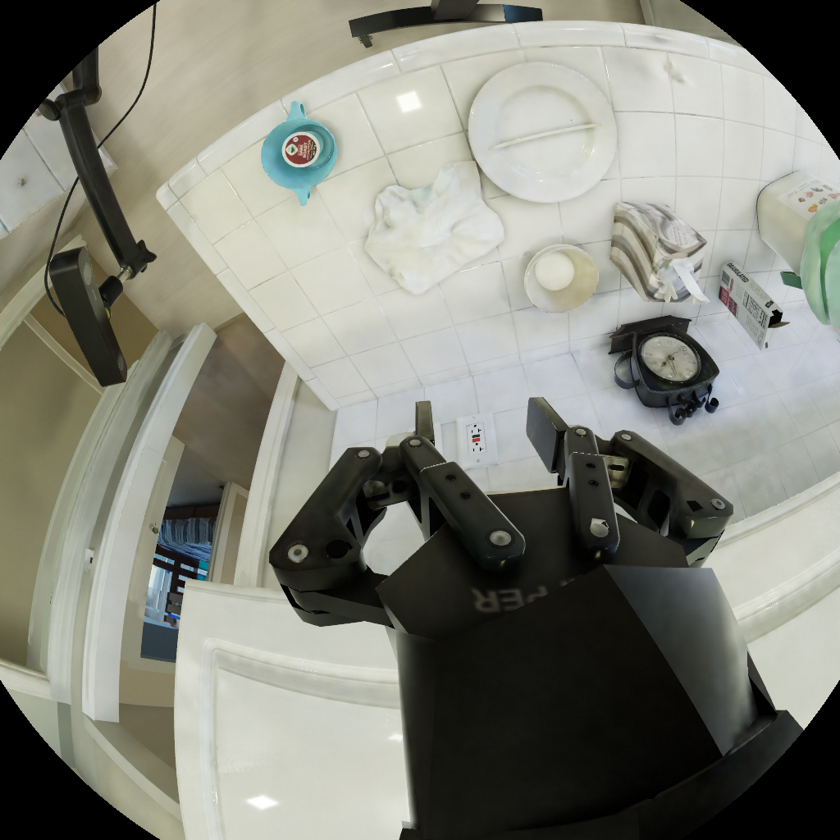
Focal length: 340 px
**Is my end effector aligned on the crumpled white cloth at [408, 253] inside 4 centimeters?**
no

**Work out whether, in its camera frame, the gripper shifts up or down to point straight at the point at [116, 346].**
up

**How far does the hand need to go straight ahead to be even with the coffee pod?**
roughly 26.7 centimeters

**Is the crumpled white cloth still farther away than 80 centimeters along the line the tool tip is pointing?**
no

**How far must I push the gripper forward so the fingertips line up with the point at [116, 346]?**
roughly 11.5 centimeters

**I want to know the distance between the gripper fingertips and the striped tissue box at [643, 255].**
roughly 42.2 centimeters

